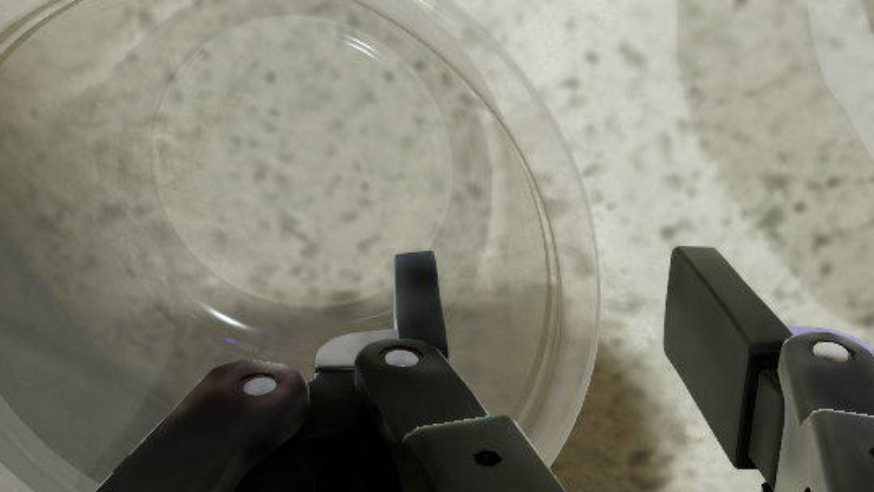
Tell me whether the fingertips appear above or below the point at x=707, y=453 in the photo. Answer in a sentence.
In the photo, the fingertips are above the point at x=707, y=453.
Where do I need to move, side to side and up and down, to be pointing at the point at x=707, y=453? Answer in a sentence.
You point straight at the point at x=707, y=453 after moving 63 mm right and 82 mm down.
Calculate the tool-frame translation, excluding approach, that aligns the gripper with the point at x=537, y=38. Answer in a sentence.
Aligning the claw with the point at x=537, y=38 in the tool frame takes 8 mm right and 35 mm up.
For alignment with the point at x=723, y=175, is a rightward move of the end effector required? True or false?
true
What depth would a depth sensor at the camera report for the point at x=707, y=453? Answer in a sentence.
Seen from the camera, the point at x=707, y=453 lies at a depth of 260 mm.
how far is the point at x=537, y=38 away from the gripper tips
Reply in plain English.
Straight-line range from the fingertips to the point at x=537, y=38: 76 mm.
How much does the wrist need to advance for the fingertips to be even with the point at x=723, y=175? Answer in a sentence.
The fingertips would come level with the point at x=723, y=175 after a forward move of 63 mm.
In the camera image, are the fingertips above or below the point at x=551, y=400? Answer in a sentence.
In the camera image, the fingertips are above the point at x=551, y=400.
